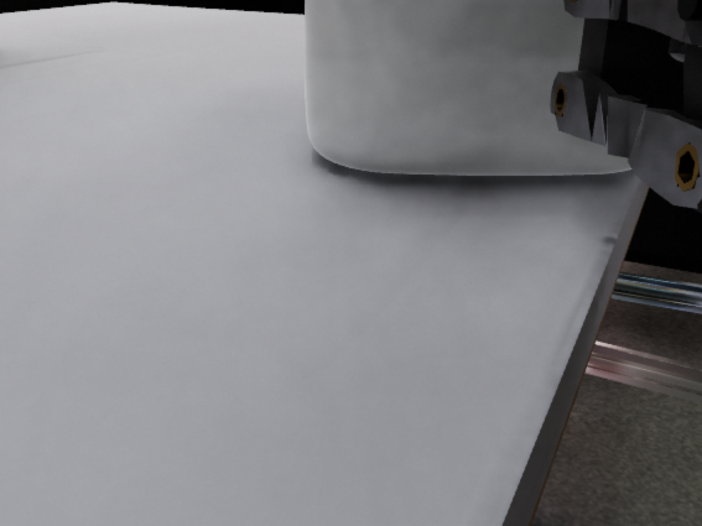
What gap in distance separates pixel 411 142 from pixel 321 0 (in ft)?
0.14

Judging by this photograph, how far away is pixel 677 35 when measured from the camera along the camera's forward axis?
0.321ft

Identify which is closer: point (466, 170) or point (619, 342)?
point (466, 170)

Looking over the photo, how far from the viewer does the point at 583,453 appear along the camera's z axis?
3.639 feet

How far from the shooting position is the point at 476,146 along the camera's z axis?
20.3cm

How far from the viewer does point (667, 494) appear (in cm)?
103.3

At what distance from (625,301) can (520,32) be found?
1.49 metres

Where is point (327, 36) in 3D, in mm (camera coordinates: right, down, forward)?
(-6, -60, 200)

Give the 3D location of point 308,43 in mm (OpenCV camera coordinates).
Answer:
(-12, -60, 209)

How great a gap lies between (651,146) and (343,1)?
0.363 ft

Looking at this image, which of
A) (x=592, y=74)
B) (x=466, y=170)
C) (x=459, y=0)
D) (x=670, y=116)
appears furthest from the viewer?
(x=466, y=170)

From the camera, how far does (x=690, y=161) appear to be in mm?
98

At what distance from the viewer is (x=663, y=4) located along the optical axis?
0.10 m

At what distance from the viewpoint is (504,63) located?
0.19 metres

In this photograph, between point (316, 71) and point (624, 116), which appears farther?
point (316, 71)

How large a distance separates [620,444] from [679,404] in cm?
17.1

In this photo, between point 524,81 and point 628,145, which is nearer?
point 628,145

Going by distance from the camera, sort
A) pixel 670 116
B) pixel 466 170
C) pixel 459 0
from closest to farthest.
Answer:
pixel 670 116 → pixel 459 0 → pixel 466 170

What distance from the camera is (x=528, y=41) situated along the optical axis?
192 millimetres

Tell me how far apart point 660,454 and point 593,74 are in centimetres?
110.5

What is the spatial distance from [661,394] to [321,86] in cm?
120.2

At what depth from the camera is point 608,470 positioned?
1.07 metres

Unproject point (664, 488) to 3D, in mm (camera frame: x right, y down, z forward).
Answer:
(428, 308, 1044)
